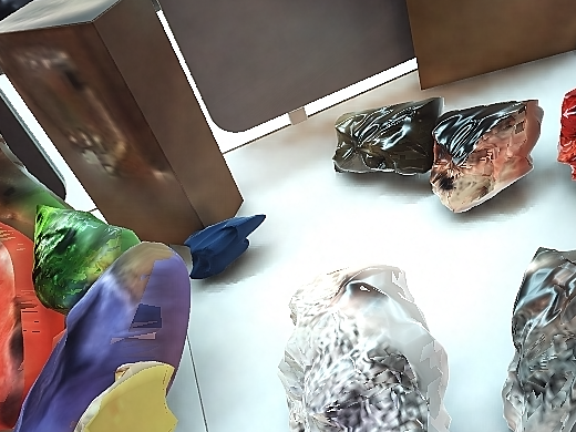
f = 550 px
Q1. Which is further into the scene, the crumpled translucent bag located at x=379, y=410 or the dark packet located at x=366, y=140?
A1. The dark packet.

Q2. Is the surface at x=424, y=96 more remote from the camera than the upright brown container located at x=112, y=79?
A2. Yep.

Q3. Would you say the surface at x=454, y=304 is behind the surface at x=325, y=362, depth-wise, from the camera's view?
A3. Yep.

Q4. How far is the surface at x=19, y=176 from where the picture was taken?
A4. About 49.8 centimetres.

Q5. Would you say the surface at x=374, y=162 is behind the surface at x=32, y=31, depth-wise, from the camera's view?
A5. Yep.

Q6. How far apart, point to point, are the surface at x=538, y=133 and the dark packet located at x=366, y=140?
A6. About 15.7 centimetres.

